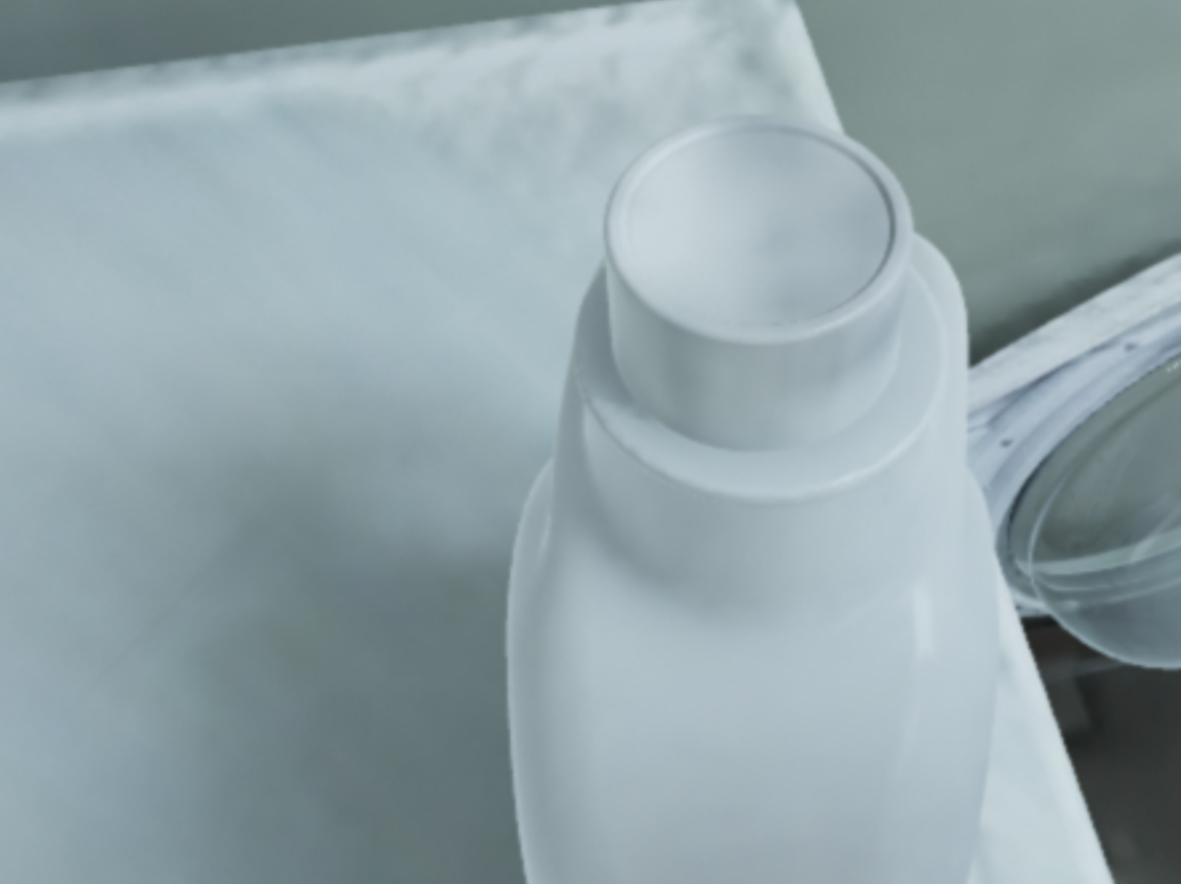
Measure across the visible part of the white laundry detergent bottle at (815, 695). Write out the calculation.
Real size ≈ 8.5 cm
Endpoints: (507, 695), (996, 695)
Size in pixels = 996 - 507 = 489 px
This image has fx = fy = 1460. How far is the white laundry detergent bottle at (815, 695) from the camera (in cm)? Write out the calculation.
Distance from the camera = focal length × real size / size in pixels = 1460 × 8.5 / 489 = 25.4 cm
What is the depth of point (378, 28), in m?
0.836
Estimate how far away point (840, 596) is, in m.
0.243
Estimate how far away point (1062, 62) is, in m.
0.972
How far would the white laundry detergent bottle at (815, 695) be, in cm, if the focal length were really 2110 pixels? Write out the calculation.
Distance from the camera = focal length × real size / size in pixels = 2110 × 8.5 / 489 = 36.7 cm
